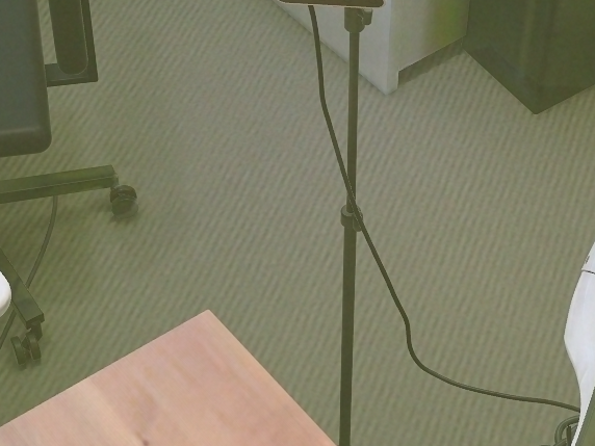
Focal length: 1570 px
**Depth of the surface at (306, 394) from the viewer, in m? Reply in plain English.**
The surface at (306, 394) sits about 2.84 m away.

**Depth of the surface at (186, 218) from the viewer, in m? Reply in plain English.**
The surface at (186, 218) sits about 3.14 m away.

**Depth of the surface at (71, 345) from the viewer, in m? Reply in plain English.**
The surface at (71, 345) sits about 2.92 m away.

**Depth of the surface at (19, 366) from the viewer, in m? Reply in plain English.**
The surface at (19, 366) sits about 2.89 m away.

